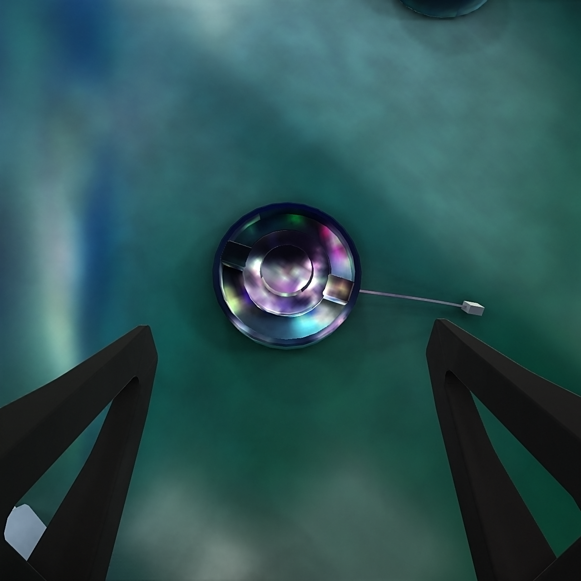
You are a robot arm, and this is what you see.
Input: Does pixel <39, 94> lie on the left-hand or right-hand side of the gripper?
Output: Left.
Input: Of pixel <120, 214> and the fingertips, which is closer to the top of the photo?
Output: Pixel <120, 214>.
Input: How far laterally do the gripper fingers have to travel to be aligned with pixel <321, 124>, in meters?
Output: Right: 0.015 meters.
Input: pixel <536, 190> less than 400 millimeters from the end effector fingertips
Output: Yes.
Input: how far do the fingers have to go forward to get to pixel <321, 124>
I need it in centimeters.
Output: 13.4 centimeters.
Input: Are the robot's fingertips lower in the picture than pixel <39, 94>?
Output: Yes.
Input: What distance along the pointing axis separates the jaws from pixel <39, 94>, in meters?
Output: 0.147 meters.
